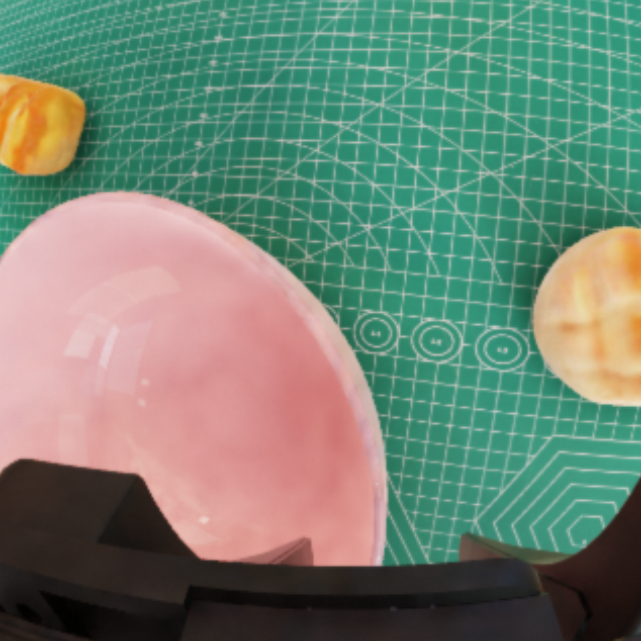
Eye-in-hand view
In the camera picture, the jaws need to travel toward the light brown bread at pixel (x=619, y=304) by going up.
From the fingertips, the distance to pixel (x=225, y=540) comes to 128 millimeters.
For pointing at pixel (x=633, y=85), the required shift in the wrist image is up.
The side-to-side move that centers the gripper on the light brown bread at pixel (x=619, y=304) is 87 millimeters to the right.
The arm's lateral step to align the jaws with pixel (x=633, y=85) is 123 millimeters to the right.
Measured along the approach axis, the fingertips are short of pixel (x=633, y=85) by 117 millimeters.
